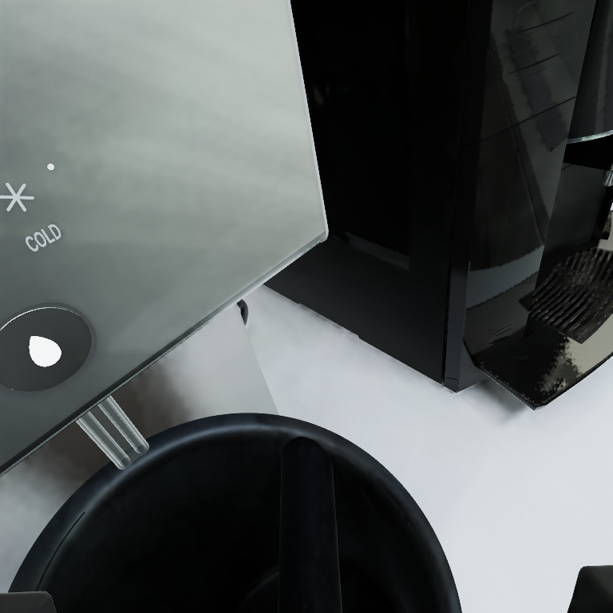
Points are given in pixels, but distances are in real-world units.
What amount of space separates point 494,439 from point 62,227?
359mm

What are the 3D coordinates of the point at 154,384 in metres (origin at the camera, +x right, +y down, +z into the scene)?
(-0.081, 0.041, 0.242)

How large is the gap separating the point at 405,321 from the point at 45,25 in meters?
0.34

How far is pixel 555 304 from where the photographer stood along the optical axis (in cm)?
40.2

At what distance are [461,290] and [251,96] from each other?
9.61 inches

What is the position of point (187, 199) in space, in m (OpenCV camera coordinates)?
(-0.029, -0.026, 0.111)

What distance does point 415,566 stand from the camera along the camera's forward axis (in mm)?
207

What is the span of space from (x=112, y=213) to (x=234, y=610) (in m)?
0.30

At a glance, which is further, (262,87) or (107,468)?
(107,468)

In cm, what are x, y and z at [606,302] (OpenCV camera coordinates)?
(25.7, -0.3, 39.2)

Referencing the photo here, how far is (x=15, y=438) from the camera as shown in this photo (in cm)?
10.4

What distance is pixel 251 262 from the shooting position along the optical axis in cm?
13.4

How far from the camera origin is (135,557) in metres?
0.22

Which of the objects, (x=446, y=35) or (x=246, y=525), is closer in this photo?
(x=446, y=35)

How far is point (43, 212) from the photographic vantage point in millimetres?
90

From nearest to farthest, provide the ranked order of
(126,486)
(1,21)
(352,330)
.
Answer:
1. (1,21)
2. (126,486)
3. (352,330)

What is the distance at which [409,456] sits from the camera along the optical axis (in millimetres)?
367

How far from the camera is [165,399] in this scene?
0.25 m

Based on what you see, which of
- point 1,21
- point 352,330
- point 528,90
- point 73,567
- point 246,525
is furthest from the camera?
point 352,330

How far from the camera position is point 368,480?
0.739 feet

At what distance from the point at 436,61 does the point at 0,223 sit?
222mm

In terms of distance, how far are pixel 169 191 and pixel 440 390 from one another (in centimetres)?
35.2
